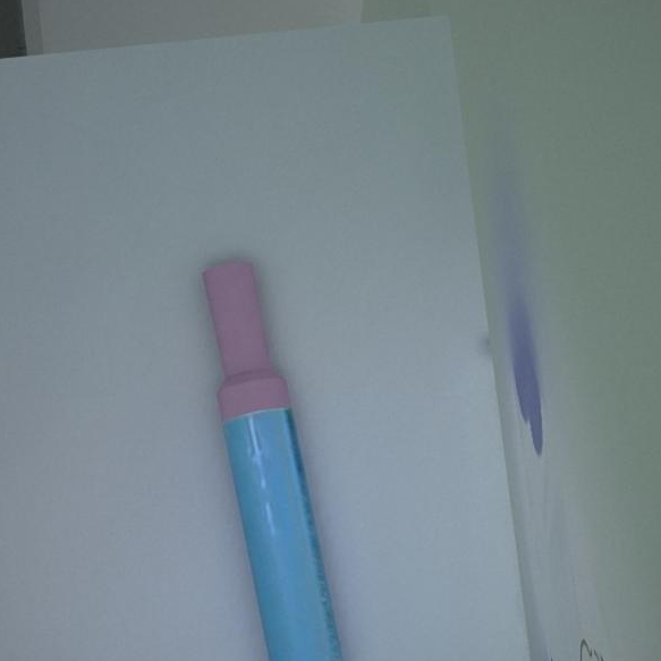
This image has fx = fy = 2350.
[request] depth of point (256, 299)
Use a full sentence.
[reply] The distance between the lens and point (256, 299) is 107.3 centimetres.
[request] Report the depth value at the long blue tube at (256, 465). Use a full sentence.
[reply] From the viewpoint of this photo, the long blue tube at (256, 465) is 104.9 centimetres away.
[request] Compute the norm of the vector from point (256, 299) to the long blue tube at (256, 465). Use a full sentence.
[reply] A straight line from point (256, 299) to the long blue tube at (256, 465) would be 7.8 centimetres long.
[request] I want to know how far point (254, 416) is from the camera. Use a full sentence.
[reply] From the lens, point (254, 416) is about 105.2 centimetres away.
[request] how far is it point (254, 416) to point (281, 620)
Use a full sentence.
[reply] The 3D distance between point (254, 416) and point (281, 620) comes to 9.2 centimetres.
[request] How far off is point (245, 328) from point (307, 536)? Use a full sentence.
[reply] The distance from point (307, 536) to point (245, 328) is 9.9 centimetres.
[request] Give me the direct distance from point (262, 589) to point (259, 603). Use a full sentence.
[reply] Measured in 3D, the distance from point (262, 589) to point (259, 603) is 0.8 centimetres.
